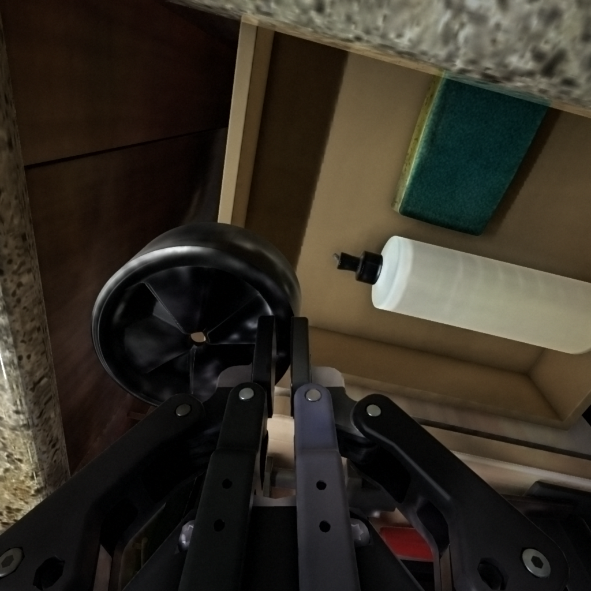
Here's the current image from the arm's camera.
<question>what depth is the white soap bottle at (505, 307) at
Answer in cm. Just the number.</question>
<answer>26.8</answer>
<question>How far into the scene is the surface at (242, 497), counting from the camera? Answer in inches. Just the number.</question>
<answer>3.2</answer>
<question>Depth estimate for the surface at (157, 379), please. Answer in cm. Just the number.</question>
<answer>16.8</answer>
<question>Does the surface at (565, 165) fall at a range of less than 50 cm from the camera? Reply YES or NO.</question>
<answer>YES</answer>
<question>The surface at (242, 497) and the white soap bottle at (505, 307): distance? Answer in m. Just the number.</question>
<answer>0.257</answer>
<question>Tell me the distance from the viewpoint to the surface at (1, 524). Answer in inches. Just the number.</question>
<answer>13.2</answer>
